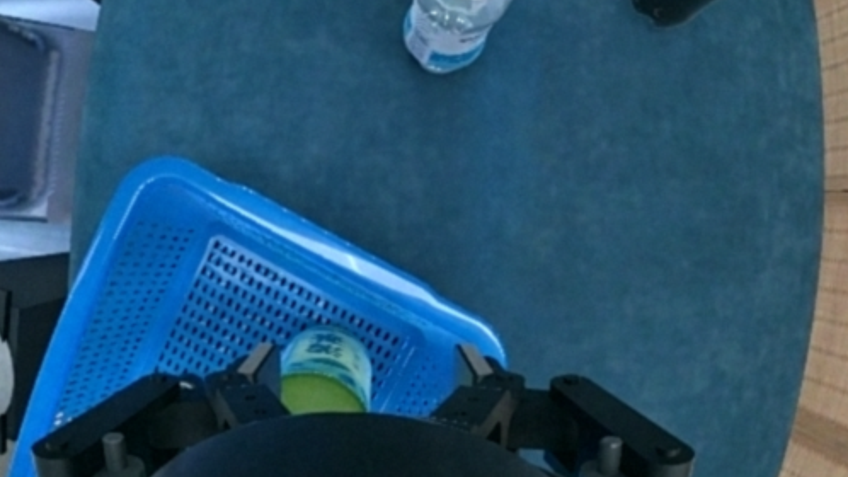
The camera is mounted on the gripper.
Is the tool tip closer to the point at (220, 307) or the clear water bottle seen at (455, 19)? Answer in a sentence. The clear water bottle seen at (455, 19) sits closer.
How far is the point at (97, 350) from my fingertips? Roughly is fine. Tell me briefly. Roughly 0.25m.
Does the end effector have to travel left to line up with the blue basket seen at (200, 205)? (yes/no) Yes.
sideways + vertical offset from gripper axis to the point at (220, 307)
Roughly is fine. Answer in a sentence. The gripper should go 0.12m to the left and 0.03m down.
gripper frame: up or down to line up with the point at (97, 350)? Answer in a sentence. In the gripper's own frame, the vertical direction toward the point at (97, 350) is down.
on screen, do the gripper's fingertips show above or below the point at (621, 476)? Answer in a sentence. The gripper's fingertips appear above the point at (621, 476) in the image.
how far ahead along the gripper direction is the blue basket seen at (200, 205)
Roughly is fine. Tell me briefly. Still 0.18m.
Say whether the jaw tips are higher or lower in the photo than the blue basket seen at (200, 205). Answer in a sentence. In the photo, the jaw tips appear lower than the blue basket seen at (200, 205).
